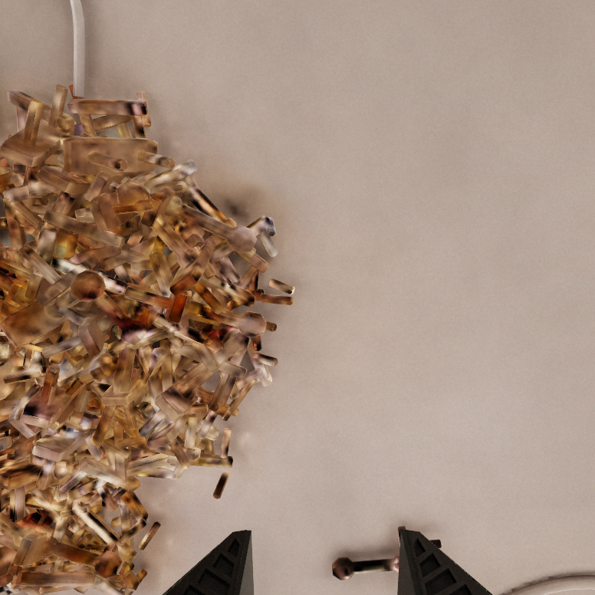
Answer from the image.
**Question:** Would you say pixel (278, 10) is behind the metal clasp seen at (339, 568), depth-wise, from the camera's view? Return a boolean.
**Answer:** false

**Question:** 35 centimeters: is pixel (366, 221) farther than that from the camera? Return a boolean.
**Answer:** false

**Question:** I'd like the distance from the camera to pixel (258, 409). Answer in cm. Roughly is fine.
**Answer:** 17 centimeters

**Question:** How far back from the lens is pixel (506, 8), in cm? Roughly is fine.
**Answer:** 13 centimeters

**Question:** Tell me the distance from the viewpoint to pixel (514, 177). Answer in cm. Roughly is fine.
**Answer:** 14 centimeters

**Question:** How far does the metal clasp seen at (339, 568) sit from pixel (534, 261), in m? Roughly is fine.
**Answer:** 0.13 meters

